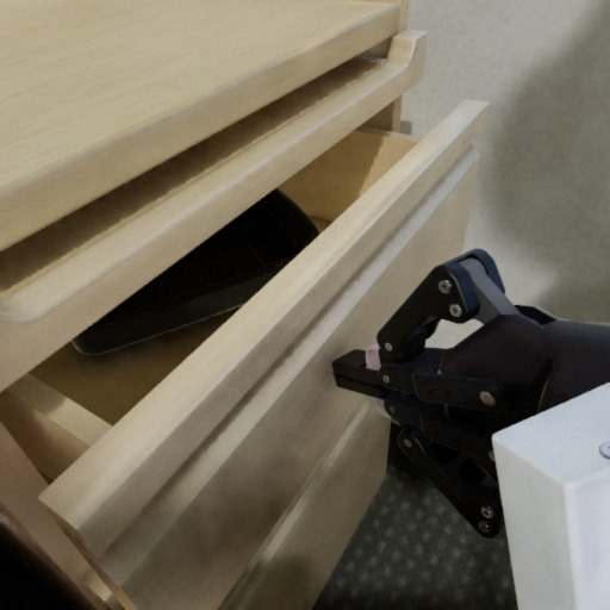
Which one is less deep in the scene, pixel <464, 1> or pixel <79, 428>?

Pixel <79, 428>.

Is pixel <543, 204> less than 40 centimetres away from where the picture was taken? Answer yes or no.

No.

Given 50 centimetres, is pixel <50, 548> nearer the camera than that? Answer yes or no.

Yes.

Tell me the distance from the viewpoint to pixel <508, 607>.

72.0 centimetres.

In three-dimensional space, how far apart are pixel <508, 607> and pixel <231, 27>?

80.6 centimetres.

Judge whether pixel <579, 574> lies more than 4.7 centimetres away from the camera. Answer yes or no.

Yes.

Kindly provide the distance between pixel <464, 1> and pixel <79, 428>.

45.3 centimetres.

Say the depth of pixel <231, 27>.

33.4 centimetres.

